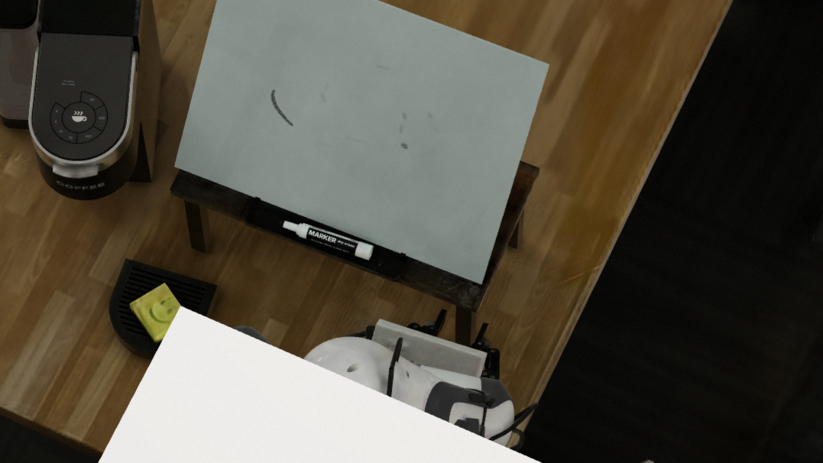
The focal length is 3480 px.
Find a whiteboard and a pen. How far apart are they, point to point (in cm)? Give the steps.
Whiteboard: at (320, 61), depth ≈ 405.7 cm
Pen: at (349, 244), depth ≈ 411.7 cm
Difference in the image plane ≈ 21.8 cm
Depth difference = 411.7 - 405.7 = 6.0 cm
Distance = √(difference in the image plane² + depth difference²) = √(21.8² + 6.0²) = 22.6 cm
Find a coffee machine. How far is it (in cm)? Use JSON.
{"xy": [91, 140], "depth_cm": 406.4}
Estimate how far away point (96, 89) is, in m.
4.091
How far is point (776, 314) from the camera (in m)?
5.117
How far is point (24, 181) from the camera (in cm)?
437.7
